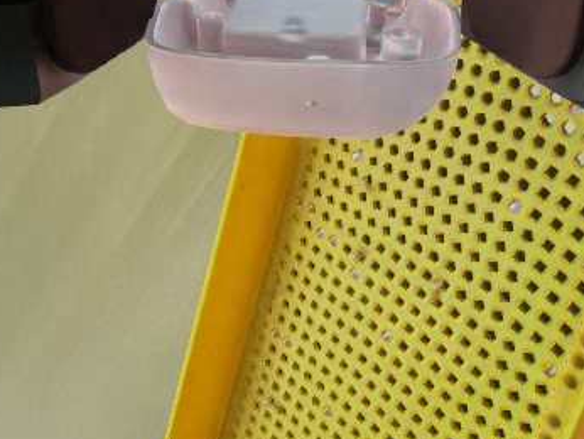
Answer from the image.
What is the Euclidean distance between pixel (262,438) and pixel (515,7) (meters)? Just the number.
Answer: 0.244
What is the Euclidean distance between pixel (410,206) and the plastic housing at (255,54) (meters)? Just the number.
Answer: 0.137
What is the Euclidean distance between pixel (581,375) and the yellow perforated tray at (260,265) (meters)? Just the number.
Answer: 0.133
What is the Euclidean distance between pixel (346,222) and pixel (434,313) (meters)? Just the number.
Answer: 0.048
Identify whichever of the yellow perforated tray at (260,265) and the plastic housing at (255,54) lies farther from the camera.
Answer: yellow perforated tray
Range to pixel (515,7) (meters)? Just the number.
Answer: 0.116
